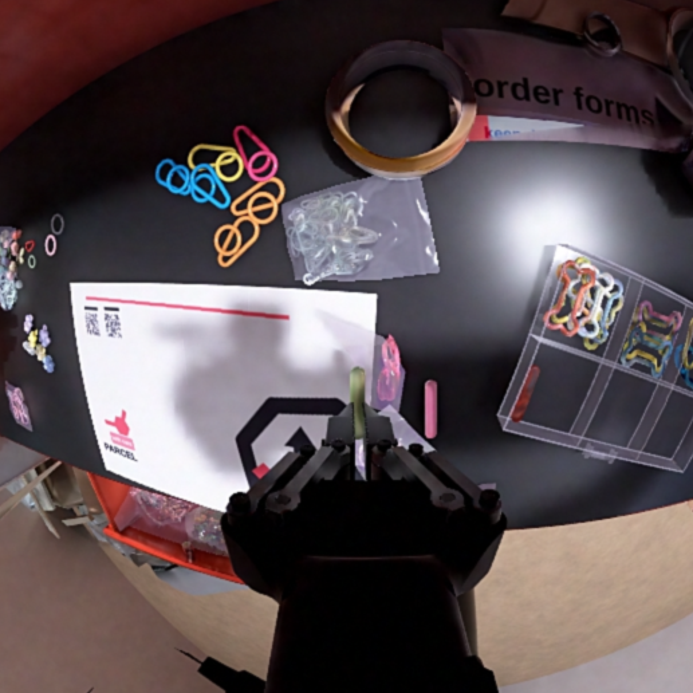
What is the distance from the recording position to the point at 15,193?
30.1cm

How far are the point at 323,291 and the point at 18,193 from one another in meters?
0.449

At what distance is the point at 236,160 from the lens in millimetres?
242

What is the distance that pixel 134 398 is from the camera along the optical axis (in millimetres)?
325

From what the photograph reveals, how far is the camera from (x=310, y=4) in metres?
0.193

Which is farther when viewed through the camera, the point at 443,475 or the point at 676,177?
the point at 676,177

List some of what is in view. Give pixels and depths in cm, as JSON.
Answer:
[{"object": "organizer box", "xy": [672, 432], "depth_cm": 22.4}, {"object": "flat brown cardboard", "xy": [527, 2], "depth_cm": 15.2}]

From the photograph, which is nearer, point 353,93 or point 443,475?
point 443,475

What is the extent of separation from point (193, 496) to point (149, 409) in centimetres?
10.8

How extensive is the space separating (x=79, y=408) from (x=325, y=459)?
15.80 inches

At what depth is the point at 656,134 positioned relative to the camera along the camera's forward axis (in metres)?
0.167

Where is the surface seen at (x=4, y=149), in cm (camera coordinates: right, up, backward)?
(-49.4, 27.9, -28.9)

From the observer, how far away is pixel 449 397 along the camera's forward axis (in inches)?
10.25

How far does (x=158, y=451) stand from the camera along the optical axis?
33.8cm

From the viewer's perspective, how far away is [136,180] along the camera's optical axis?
263 mm

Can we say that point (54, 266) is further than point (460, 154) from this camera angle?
Yes

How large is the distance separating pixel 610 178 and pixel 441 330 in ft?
0.575

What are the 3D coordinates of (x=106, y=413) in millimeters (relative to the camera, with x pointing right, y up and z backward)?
(-275, -78, -343)
